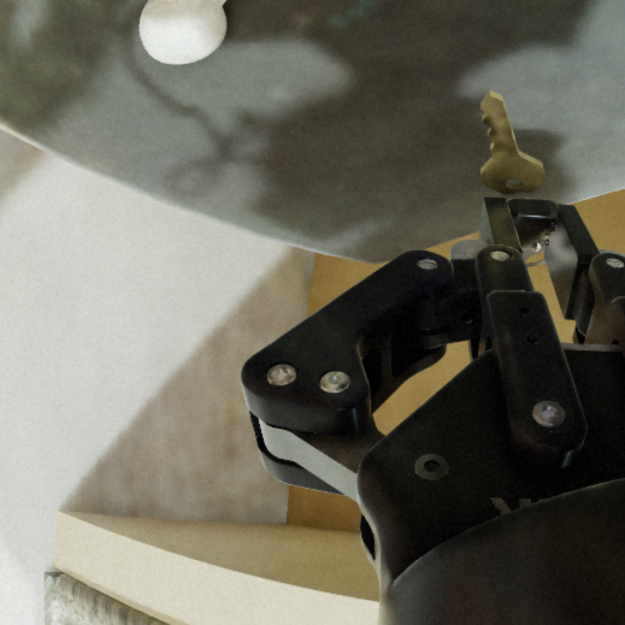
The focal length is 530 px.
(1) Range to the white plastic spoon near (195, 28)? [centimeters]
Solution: Roughly 18.5 cm
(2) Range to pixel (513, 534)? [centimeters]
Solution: Roughly 4.7 cm
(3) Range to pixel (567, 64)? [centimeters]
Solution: Roughly 18.3 cm
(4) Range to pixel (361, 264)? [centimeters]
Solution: Roughly 85.4 cm
